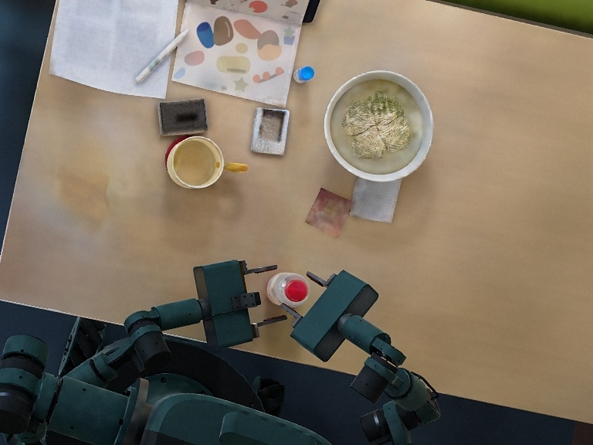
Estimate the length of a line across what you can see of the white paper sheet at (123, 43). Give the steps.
Actual size ≈ 20.7 cm
Endpoints: (54, 35), (164, 48)
Size in pixels = √((164 - 54)² + (48 - 35)²) = 111 px
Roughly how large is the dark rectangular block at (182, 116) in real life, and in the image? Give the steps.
Actual size ≈ 9.0 cm
Endpoints: (159, 119), (206, 114)
Size in pixels = √((206 - 159)² + (119 - 114)²) = 47 px
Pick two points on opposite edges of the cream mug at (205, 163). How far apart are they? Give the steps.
Actual size ≈ 9.2 cm
Endpoints: (195, 136), (213, 183)
Size in pixels = √((213 - 195)² + (183 - 136)²) = 50 px
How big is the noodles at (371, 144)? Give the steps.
Actual size ≈ 5.9 cm
Endpoints: (353, 153), (382, 139)
Size in pixels = √((382 - 353)² + (153 - 139)²) = 32 px
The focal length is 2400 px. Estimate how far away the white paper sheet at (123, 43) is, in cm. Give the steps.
Distance = focal length × actual size / size in pixels = 2400 × 20.7 / 111 = 447.6 cm
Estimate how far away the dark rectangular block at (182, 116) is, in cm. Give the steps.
Distance = focal length × actual size / size in pixels = 2400 × 9.0 / 47 = 459.6 cm
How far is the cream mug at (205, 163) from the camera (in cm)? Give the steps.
Distance = focal length × actual size / size in pixels = 2400 × 9.2 / 50 = 441.6 cm
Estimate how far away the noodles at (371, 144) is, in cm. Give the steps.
Distance = focal length × actual size / size in pixels = 2400 × 5.9 / 32 = 442.5 cm
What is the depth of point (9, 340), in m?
4.01
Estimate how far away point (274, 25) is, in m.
4.51
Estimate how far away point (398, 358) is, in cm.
408.3
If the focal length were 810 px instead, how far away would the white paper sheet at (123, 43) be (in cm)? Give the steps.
Distance = focal length × actual size / size in pixels = 810 × 20.7 / 111 = 151.1 cm
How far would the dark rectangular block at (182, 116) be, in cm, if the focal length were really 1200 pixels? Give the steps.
Distance = focal length × actual size / size in pixels = 1200 × 9.0 / 47 = 229.8 cm
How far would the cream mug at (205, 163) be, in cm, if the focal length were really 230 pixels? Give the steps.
Distance = focal length × actual size / size in pixels = 230 × 9.2 / 50 = 42.3 cm
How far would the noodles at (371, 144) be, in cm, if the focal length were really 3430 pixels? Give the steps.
Distance = focal length × actual size / size in pixels = 3430 × 5.9 / 32 = 632.4 cm
